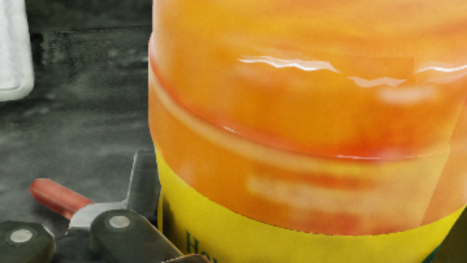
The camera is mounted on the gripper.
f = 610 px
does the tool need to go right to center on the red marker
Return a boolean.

false

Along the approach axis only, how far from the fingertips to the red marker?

6.0 in

